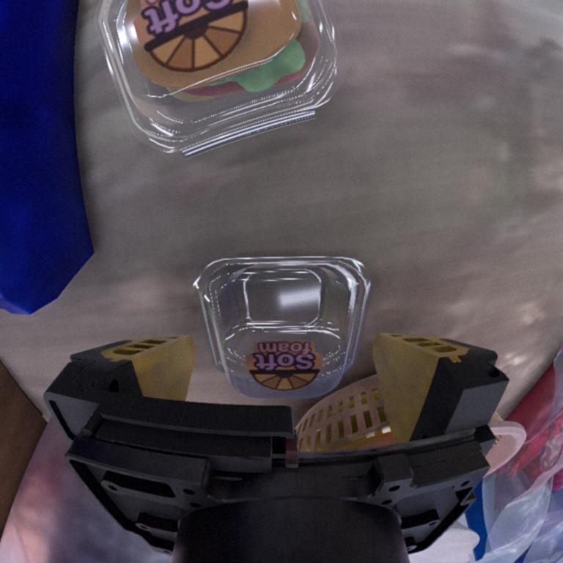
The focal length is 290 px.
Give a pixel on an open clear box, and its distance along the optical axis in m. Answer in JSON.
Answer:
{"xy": [300, 351], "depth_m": 0.114}

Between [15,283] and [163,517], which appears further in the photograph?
[15,283]

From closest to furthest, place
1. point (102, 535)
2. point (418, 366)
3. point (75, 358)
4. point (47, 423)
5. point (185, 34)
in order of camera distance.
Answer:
point (185, 34)
point (75, 358)
point (418, 366)
point (102, 535)
point (47, 423)

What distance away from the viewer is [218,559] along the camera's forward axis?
3.4cm

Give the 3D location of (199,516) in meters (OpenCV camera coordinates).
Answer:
(-0.017, 0.049, 0.045)

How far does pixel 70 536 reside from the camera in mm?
151

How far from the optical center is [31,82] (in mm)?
64

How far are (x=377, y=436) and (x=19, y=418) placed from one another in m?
0.38

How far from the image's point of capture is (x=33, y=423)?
0.786 feet

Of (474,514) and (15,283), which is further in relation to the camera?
(474,514)

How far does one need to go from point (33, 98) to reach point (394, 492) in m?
0.17

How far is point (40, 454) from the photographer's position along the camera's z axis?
0.728 feet

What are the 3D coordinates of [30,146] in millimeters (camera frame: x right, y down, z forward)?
(-97, -52, 76)

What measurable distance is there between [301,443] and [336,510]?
0.15m

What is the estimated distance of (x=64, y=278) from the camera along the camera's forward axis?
0.370ft

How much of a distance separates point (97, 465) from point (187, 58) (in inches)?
3.85

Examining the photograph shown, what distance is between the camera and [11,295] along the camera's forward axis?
0.08 metres

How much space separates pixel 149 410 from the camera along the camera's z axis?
59mm
